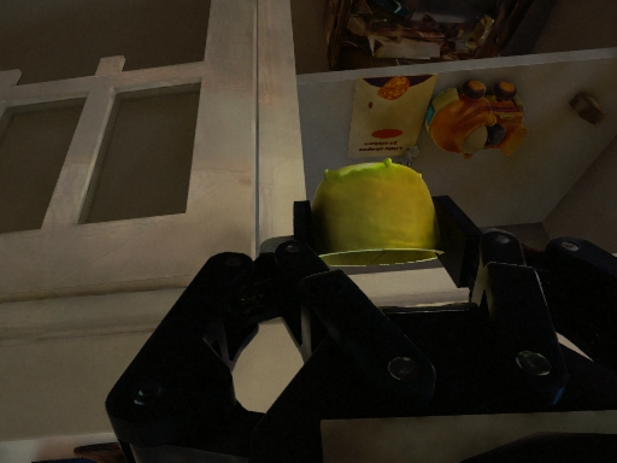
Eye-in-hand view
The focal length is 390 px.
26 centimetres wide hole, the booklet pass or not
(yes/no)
yes
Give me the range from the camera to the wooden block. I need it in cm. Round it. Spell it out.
fifty-three centimetres
